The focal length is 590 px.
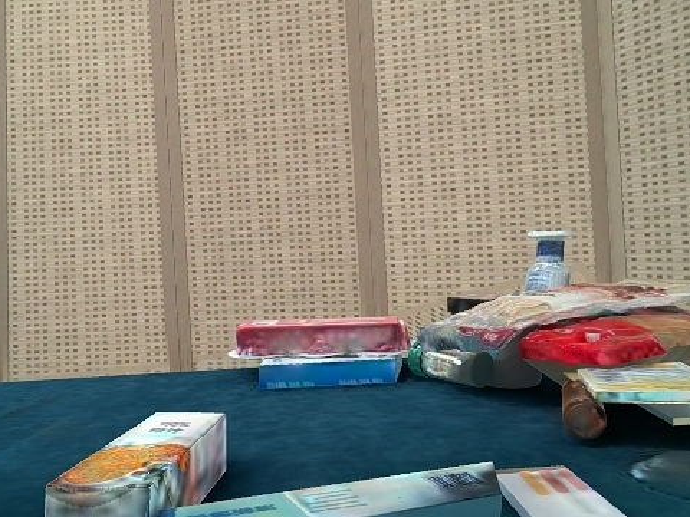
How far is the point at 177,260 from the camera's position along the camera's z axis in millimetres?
1475

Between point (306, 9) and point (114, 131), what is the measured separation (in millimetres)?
561

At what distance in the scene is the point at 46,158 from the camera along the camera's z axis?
4.820 ft

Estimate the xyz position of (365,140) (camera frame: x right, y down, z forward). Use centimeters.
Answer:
(4.9, -28.0, 140.3)

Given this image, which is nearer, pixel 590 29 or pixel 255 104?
pixel 590 29

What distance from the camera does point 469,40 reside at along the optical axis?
134.7 cm

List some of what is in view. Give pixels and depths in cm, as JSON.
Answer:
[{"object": "red package", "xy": [390, 332], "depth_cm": 67.3}]

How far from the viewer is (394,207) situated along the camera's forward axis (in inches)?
54.99

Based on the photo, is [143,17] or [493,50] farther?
[143,17]

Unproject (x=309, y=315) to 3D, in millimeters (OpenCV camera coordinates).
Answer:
(-86, 138, 1438)

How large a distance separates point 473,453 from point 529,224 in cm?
97.9

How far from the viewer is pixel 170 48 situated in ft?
4.779

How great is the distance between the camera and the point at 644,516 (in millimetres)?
330

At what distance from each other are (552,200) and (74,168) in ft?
3.770

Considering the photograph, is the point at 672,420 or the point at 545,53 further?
the point at 545,53

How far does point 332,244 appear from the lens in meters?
1.425

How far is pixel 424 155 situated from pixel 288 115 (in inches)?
13.46

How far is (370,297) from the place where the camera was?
1.414 metres
